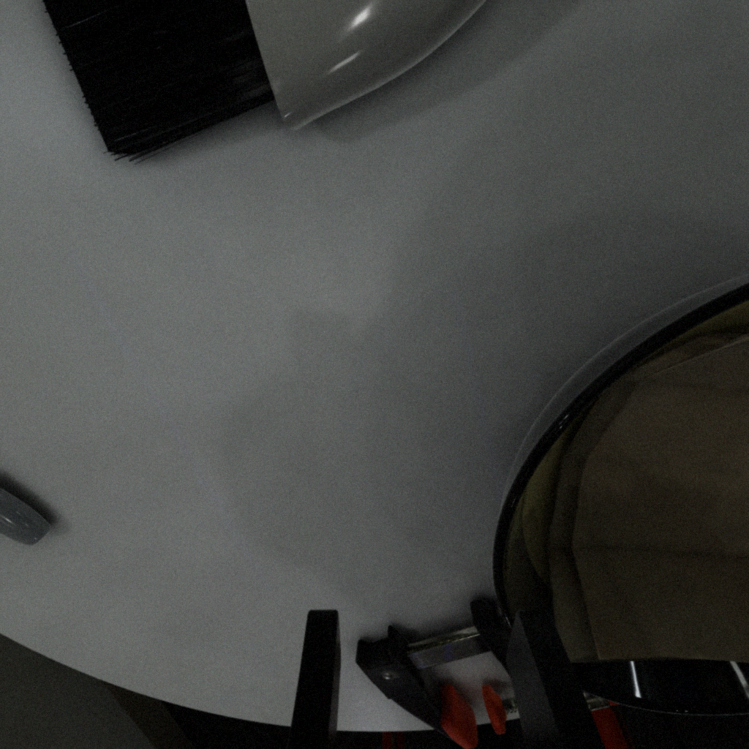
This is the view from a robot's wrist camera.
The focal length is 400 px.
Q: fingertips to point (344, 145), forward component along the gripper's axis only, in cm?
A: 9.8 centimetres
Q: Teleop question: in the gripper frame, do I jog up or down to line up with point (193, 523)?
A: Down
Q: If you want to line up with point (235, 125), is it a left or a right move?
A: Left
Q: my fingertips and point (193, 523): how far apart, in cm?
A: 16.3 centimetres
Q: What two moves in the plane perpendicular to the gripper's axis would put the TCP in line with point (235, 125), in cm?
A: 6.1 centimetres to the left; 11.9 centimetres up
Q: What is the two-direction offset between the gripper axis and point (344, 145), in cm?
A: 2.4 centimetres to the left; 11.3 centimetres up
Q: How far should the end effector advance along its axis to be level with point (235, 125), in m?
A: 0.099 metres
